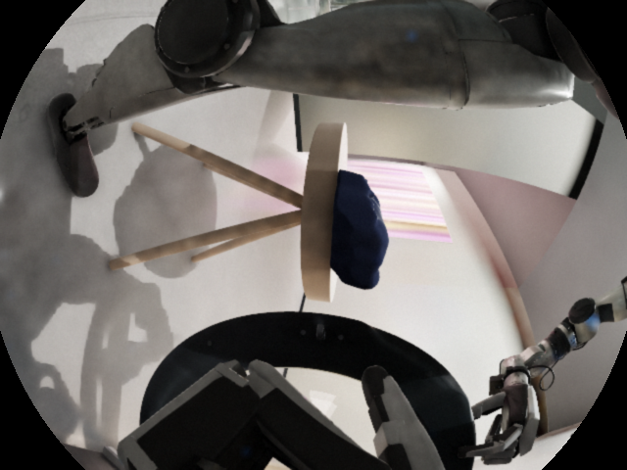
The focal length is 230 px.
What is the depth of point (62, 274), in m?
0.221
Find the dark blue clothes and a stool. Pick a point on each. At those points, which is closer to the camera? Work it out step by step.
Dark blue clothes: at (364, 246), depth: about 23.0 cm
Stool: at (310, 219), depth: about 27.0 cm
Comparison: 23.0 < 27.0
Closer to the camera: dark blue clothes
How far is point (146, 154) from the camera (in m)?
0.416
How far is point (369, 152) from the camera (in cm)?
166.1
